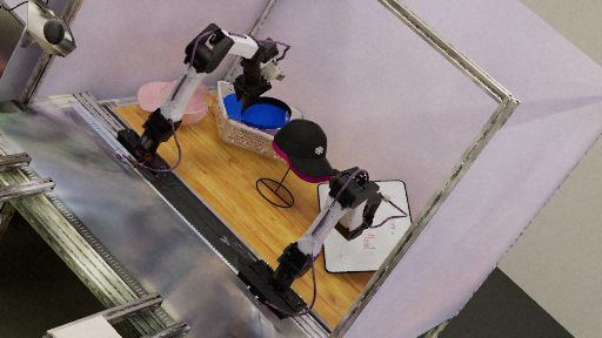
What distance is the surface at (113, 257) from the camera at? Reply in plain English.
The estimated depth of the surface at (113, 257) from the camera is 3.12 metres.

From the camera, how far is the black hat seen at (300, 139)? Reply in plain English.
From where the picture was taken, the black hat seen at (300, 139) is about 3.70 metres away.

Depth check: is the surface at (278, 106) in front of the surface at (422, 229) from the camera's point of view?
No.

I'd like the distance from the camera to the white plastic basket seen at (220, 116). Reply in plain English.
Looking through the camera, the white plastic basket seen at (220, 116) is about 3.97 metres away.

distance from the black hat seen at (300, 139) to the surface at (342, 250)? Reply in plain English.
The estimated distance from the surface at (342, 250) to the black hat seen at (300, 139) is 0.38 metres.

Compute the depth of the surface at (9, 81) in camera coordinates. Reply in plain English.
The photo places the surface at (9, 81) at a depth of 3.54 metres.

